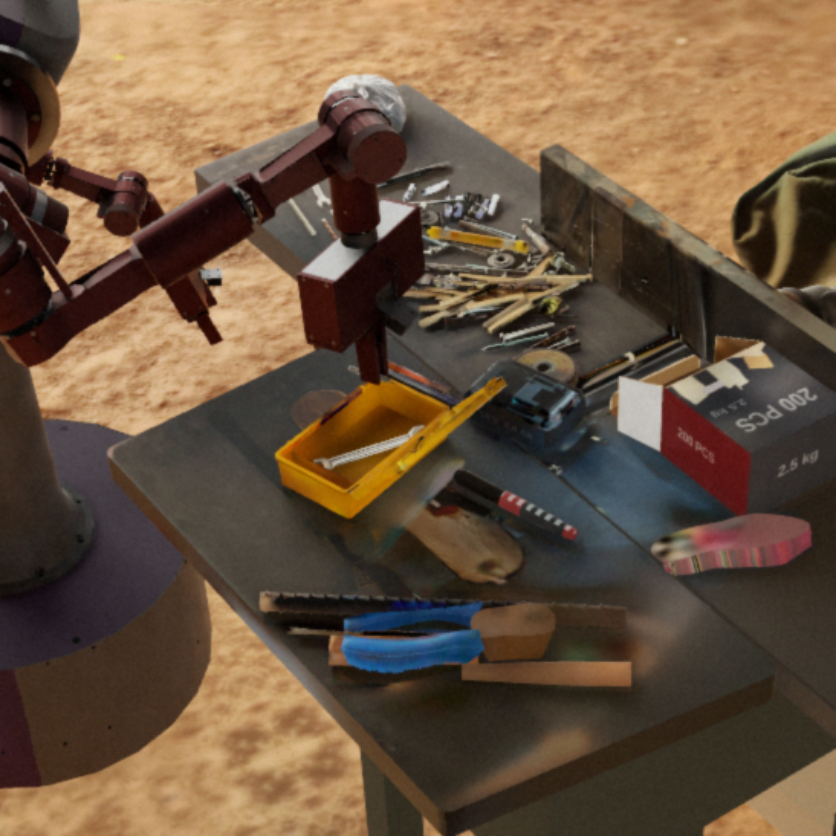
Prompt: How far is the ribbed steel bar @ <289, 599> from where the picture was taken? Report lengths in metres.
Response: 2.0 m

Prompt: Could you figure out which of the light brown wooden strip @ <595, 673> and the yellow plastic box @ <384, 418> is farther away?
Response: the yellow plastic box

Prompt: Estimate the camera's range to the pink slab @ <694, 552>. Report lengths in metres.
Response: 2.0 m

